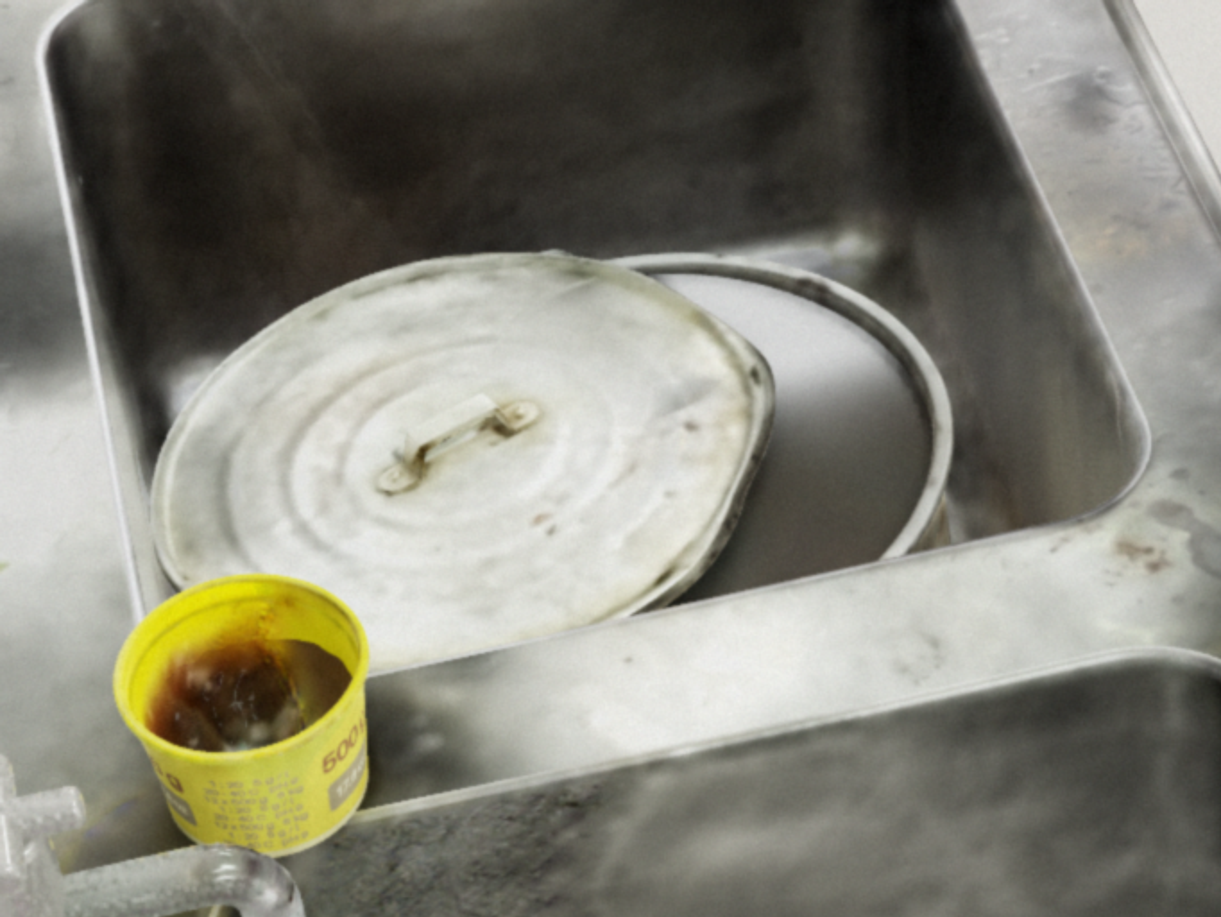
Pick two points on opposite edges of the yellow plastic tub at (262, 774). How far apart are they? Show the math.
Real size ≈ 11.5 cm
Opposite edges: (120, 711), (364, 718)
Apparent size = sqrt((364 - 120)^2 + (718 - 711)^2) = 244 px
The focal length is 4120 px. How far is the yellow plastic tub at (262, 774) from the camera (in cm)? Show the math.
Distance from the camera = focal length * real size / apparent size = 4120 * 11.5 / 244 = 194.2 cm
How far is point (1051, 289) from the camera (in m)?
2.274
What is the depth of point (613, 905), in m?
2.063
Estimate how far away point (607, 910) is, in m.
2.065
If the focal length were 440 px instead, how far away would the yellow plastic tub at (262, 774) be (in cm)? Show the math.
Distance from the camera = focal length * real size / apparent size = 440 * 11.5 / 244 = 20.7 cm
